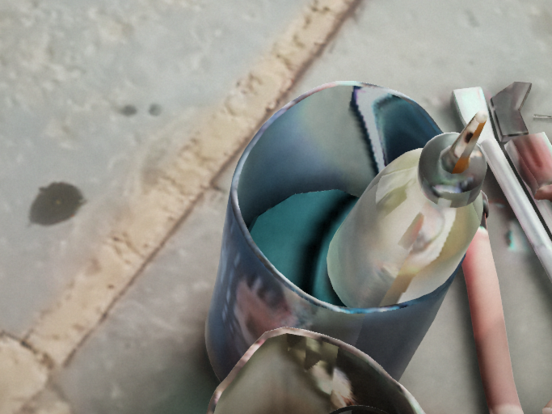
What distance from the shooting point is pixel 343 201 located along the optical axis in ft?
2.576

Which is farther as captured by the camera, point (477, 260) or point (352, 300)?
point (477, 260)

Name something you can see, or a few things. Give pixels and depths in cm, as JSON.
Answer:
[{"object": "big screwdriver", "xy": [524, 210], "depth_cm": 85.2}, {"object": "bottle", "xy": [427, 187], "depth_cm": 64.1}, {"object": "dark grey notched block", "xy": [503, 101], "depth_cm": 89.5}, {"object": "red screwdriver", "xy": [535, 152], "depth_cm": 86.0}]

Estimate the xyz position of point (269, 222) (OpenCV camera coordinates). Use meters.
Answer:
(-0.003, 0.007, 0.779)

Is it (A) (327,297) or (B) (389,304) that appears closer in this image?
(B) (389,304)

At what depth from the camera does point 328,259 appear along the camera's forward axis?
73.9 cm

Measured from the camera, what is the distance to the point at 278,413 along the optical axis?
730 mm

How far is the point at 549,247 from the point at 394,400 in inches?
7.90

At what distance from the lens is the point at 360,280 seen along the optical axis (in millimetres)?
706

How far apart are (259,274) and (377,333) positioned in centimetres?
5.5

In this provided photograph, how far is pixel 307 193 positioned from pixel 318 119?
0.040m

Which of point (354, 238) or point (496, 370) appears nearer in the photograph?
point (354, 238)

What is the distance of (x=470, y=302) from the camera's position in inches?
32.43

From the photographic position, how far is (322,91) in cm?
74.9

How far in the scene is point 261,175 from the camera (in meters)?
0.772

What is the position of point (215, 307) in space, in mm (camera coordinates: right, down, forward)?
(-27, 45, 783)

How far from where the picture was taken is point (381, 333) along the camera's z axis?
0.719m

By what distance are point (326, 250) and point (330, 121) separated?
57 mm
